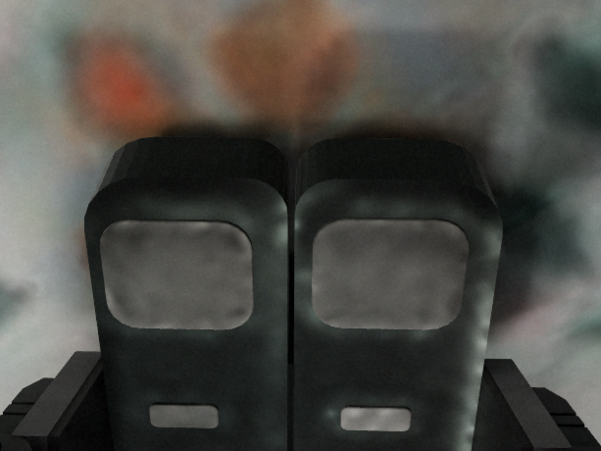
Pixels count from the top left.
(1) Less than 9.2 centimetres from the camera: is that where the black folded stand near (165, 310) is?
Solution: Nope
(2) Less than 33 centimetres from the camera: is that where point (141, 358) is?
Solution: Yep
(3) Less than 20 centimetres from the camera: is that where point (300, 237) is?
Solution: Yep
